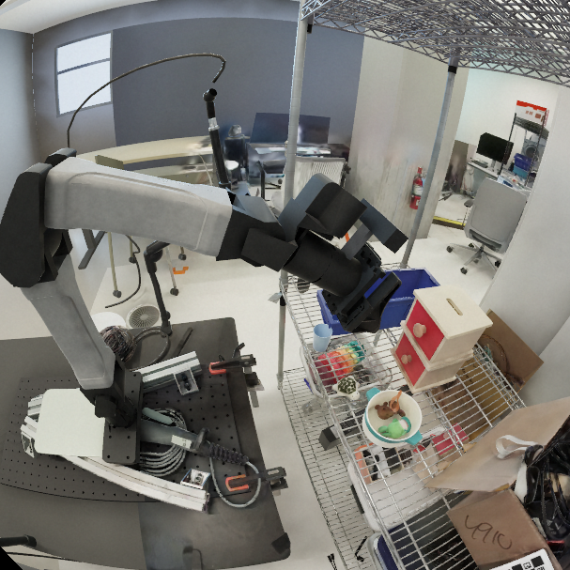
Prompt: How far is the grey handle at pixel (163,438) from where the picture was taken (cm)? Roughly is fine.
Response: 45

Prompt: How far is the wooden coin box at pixel (446,314) from where the picture was taken (cm)? Roughly is fine.
Response: 53

Prompt: How far is point (175,502) from where the picture was taken (cm)? Roughly is fine.
Response: 35

Prompt: How far is point (161,250) from where the picture was taken (cm)? Roughly is fine.
Response: 62

Prompt: How far is point (263,208) from where the picture was taken (cm)? Roughly is fine.
Response: 29

Prompt: How far is point (176,416) from where the picture was taken (cm)? Roughly is fine.
Response: 51

Prompt: Assess if point (353,207) is at a larger distance from the camera than point (115,482).
Response: No

